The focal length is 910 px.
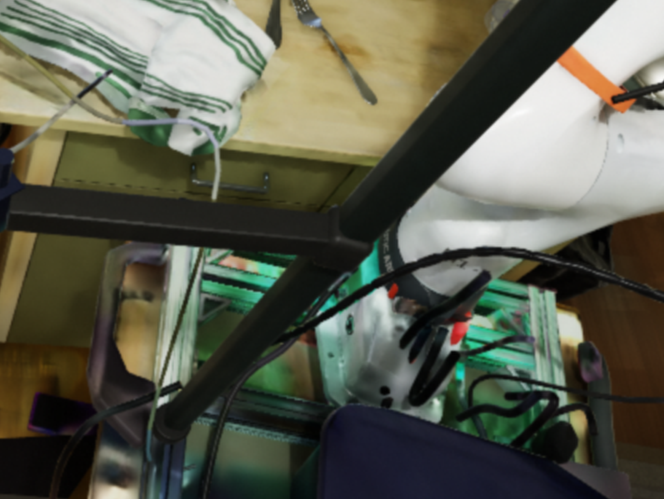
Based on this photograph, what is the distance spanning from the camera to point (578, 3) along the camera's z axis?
410 millimetres

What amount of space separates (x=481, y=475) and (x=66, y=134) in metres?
0.633

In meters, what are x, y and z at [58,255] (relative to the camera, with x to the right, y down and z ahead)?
(-0.435, 0.011, 1.402)

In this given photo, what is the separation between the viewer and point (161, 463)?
3.035ft

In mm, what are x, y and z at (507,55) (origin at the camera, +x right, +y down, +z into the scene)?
(77, -89, 441)

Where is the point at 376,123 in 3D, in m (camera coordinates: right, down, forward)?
(0.053, -0.164, 1.222)

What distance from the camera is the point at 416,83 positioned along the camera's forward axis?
1284 mm

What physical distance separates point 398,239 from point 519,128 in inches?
9.57

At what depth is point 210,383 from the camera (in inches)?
31.94

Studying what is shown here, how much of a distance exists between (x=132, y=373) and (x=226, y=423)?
11.9 centimetres

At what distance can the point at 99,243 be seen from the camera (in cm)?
138.0

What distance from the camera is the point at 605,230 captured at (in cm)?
245.5

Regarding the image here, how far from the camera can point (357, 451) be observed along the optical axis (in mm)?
892

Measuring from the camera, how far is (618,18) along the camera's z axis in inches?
29.19

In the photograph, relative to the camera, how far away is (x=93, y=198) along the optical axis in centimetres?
52.5
